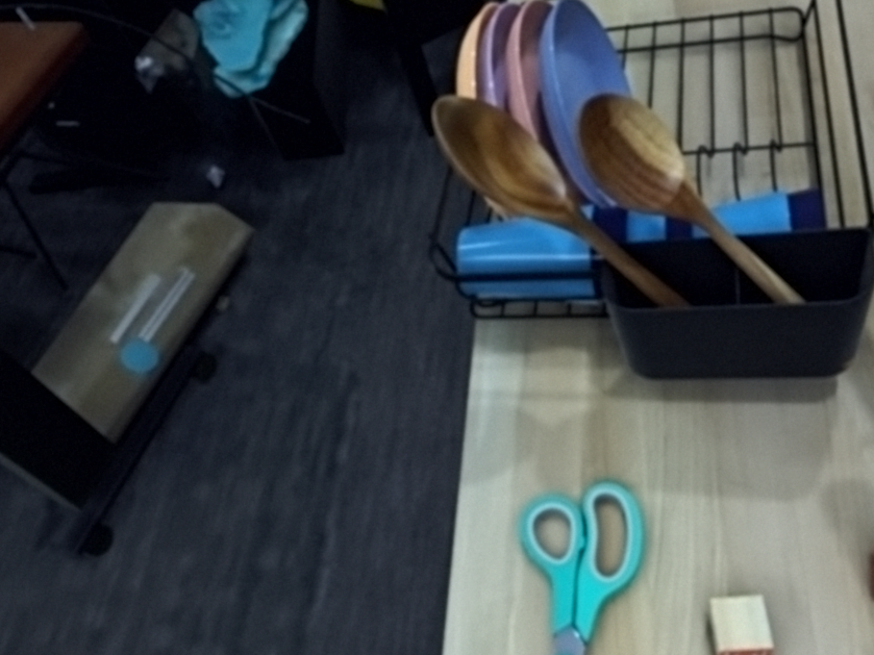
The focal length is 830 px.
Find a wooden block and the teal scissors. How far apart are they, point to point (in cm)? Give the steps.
Wooden block: pixel (737, 644), depth: about 46.8 cm
Teal scissors: pixel (573, 644), depth: about 51.1 cm
Offset across the image: about 8.7 cm
Depth offset = 51.1 - 46.8 = 4.3 cm
Total distance = sqrt(offset across the image^2 + depth offset^2) = sqrt(8.7^2 + 4.3^2) = 9.7 cm
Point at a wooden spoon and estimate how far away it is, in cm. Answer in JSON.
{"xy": [621, 154], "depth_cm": 48.6}
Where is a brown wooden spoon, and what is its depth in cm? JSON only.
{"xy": [500, 161], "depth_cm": 50.9}
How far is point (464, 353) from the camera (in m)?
1.736
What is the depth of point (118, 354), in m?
1.856
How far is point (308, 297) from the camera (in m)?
1.940
